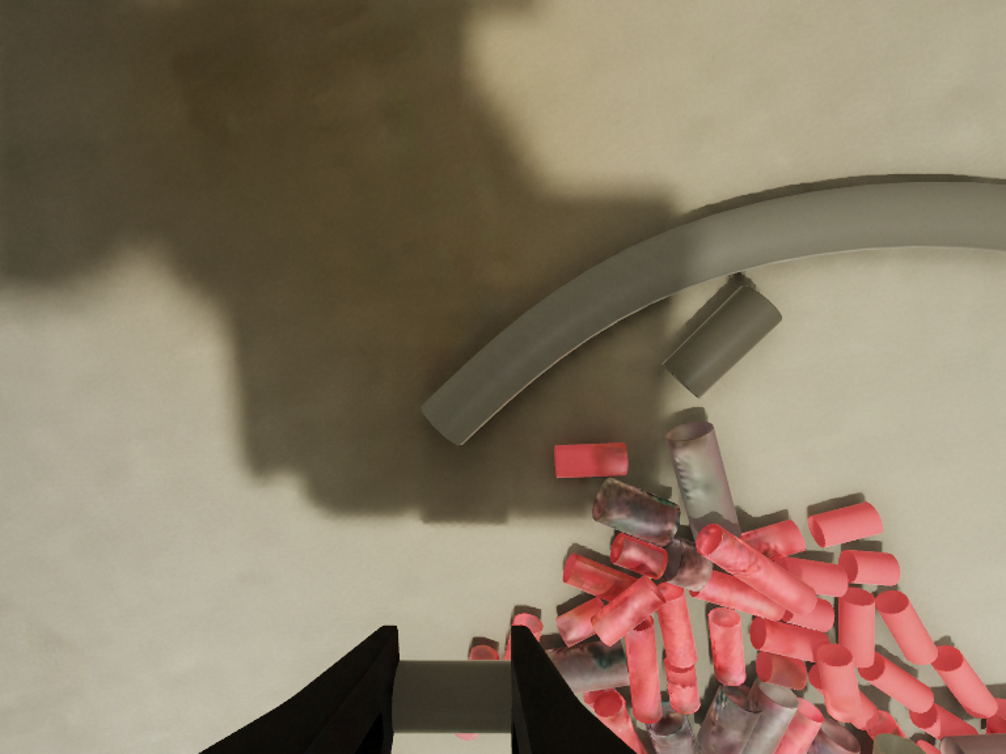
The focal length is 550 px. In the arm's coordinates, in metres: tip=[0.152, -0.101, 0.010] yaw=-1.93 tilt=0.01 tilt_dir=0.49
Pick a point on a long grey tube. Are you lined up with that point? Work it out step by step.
Long grey tube: at (504, 364)
Where the gripper would land: (471, 537)
Gap right in the image ≈ 0.009 m
Gap up in the image ≈ 0.049 m
Image right, in the arm's axes = (cos(yaw), sin(yaw)) = (cos(-1.93), sin(-1.93)) = (-0.352, -0.936)
Image up, in the arm's axes = (-sin(yaw), cos(yaw)) = (0.936, -0.352)
Move = gap right × image right + gap up × image up = 0.009 × (-0.352, -0.936) + 0.049 × (0.936, -0.352) = (0.043, -0.026) m
Goal = tip + move = (0.152, -0.101) + (0.043, -0.026) = (0.195, -0.127) m
Length of the move = √(0.043² + (-0.026)²) = 0.050 m
Lined up (within 0.02 m)? 0.050 ≥ 0.02, so no
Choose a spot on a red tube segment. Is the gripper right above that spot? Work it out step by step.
Red tube segment: at (841, 700)
Where the gripper would land: (471, 537)
Gap right in the image ≈ 0.094 m
Gap up in the image ≈ -0.035 m
Image right, in the arm's axes = (cos(yaw), sin(yaw)) = (cos(-1.93), sin(-1.93)) = (-0.352, -0.936)
Image up, in the arm's axes = (-sin(yaw), cos(yaw)) = (0.936, -0.352)
Move = gap right × image right + gap up × image up = 0.094 × (-0.352, -0.936) + (-0.035) × (0.936, -0.352) = (-0.066, -0.076) m
Goal = tip + move = (0.152, -0.101) + (-0.066, -0.076) = (0.086, -0.177) m
Length of the move = √((-0.066)² + (-0.076)²) = 0.101 m
Lined up (within 0.02 m)? 0.101 ≥ 0.02, so no
